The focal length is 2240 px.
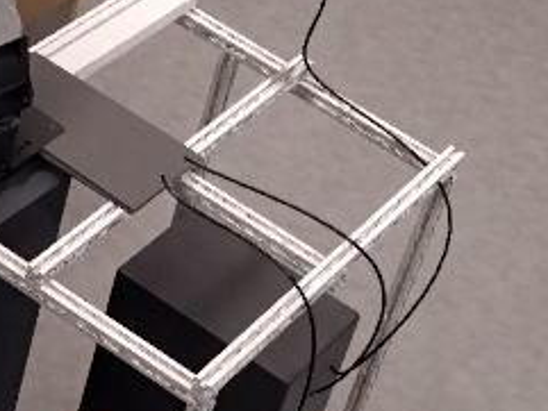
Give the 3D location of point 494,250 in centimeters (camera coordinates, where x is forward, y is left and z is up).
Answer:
(350.5, -34.5, -7.1)

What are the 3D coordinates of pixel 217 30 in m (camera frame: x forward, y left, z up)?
(2.617, 0.067, 0.205)

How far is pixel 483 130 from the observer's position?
3714 millimetres

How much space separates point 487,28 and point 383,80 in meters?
0.280

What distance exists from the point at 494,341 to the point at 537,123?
54.1 cm

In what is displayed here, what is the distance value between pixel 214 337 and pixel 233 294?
2.89 inches

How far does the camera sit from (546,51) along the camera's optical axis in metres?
3.916

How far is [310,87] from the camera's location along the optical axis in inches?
101.44

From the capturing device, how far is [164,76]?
362.2cm

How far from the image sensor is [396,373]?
3262mm

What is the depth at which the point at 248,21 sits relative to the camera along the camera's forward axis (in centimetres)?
377.7

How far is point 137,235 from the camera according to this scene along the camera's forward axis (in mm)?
3341

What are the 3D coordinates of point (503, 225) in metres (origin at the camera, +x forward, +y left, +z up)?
(3.553, -0.364, -0.032)

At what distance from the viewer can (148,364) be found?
7.239 ft

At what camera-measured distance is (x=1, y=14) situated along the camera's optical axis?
222.2cm
